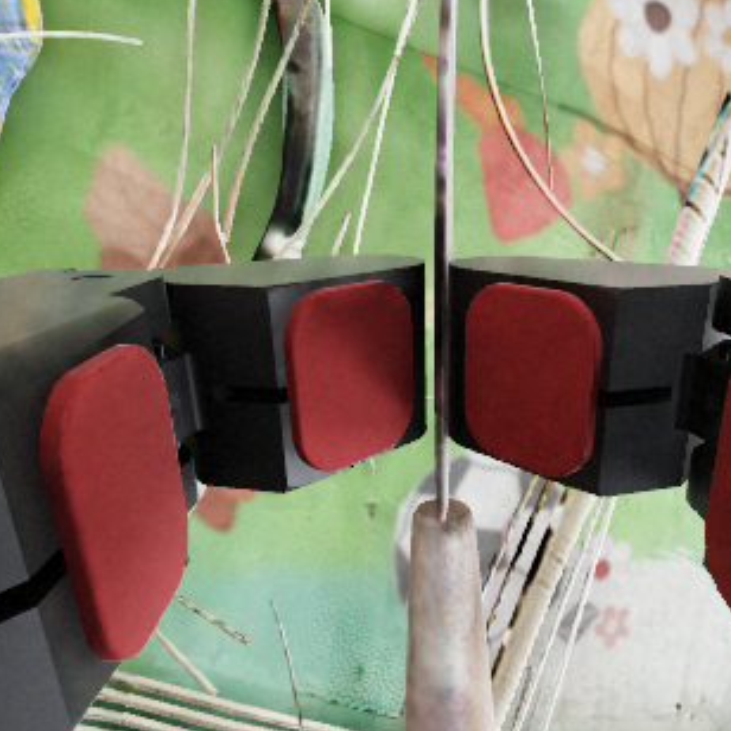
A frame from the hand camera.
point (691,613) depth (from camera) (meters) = 0.279
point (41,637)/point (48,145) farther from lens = point (48,145)
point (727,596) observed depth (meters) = 0.077
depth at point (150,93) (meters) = 0.229
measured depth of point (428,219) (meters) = 0.252
